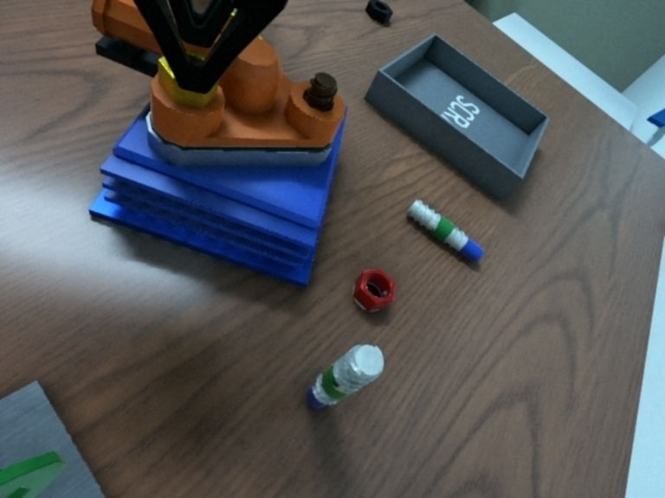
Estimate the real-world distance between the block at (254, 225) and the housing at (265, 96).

Roughly 9.0 cm

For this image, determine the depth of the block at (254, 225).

Roughly 26.7 cm

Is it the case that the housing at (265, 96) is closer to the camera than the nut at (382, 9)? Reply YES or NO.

YES

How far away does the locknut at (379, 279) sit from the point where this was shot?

Roughly 33.0 cm

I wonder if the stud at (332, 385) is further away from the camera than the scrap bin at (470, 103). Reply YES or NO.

NO

